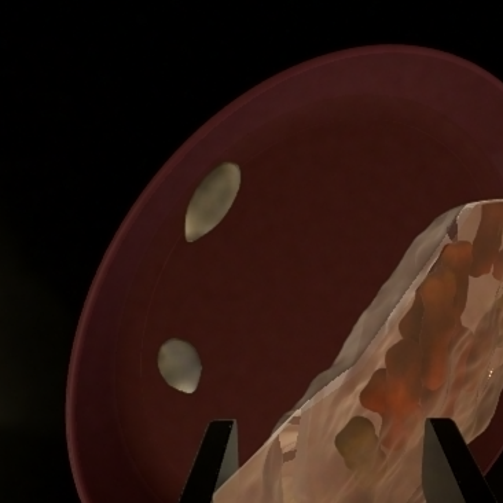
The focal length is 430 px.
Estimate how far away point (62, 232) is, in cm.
10.3
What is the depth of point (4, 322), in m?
0.102
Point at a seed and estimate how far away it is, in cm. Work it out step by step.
Location: (226, 176)
Edge pixels: (191, 241), (231, 162)
Size in the image = sqrt((231 - 191)^2 + (241 - 162)^2) = 89 px
Real size ≈ 2.4 cm
Distance = focal length * real size / size in the image = 430 * 2.4 / 89 = 11.6 cm
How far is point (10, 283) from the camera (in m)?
0.101
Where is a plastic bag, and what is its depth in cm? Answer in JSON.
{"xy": [396, 353], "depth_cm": 11.2}
